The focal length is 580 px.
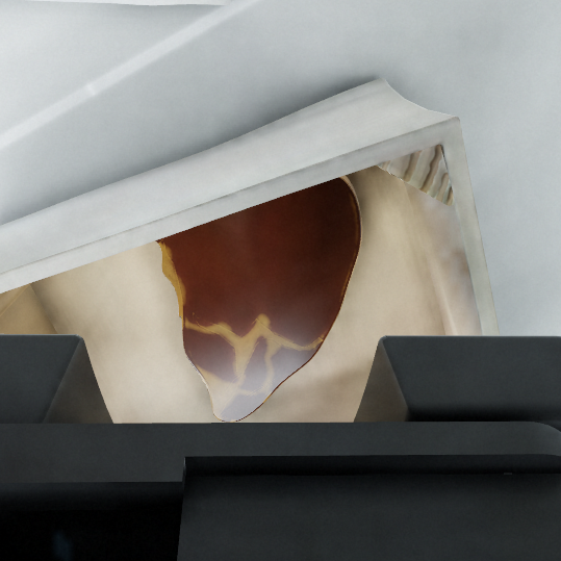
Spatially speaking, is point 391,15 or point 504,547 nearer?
point 504,547

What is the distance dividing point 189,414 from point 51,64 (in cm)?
12.6

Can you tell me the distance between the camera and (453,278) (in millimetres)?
148

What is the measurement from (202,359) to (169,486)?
6.21 inches

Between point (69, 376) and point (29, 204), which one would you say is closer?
point (69, 376)

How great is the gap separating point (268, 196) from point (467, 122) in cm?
9.0

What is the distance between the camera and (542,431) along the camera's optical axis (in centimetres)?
4.2

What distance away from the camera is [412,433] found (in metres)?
0.041

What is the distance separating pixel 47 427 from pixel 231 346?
15.2 centimetres

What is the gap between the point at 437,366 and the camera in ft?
0.159

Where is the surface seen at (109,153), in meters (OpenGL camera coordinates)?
(-0.053, 0.039, -0.179)

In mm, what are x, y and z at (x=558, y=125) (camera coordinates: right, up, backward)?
(87, 49, -185)

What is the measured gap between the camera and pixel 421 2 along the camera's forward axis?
6.64 inches

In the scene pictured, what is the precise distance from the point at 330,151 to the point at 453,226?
0.033 m

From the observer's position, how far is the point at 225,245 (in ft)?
0.584

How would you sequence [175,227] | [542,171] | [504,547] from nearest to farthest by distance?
[504,547] → [175,227] → [542,171]

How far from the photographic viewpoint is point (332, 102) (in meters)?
0.171

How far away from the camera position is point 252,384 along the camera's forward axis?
19.8 centimetres

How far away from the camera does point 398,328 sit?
204 millimetres

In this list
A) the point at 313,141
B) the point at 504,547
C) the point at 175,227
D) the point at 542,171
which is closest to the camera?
the point at 504,547

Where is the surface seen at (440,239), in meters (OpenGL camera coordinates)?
(0.040, 0.010, -0.146)

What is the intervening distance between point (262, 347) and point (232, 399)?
23 millimetres
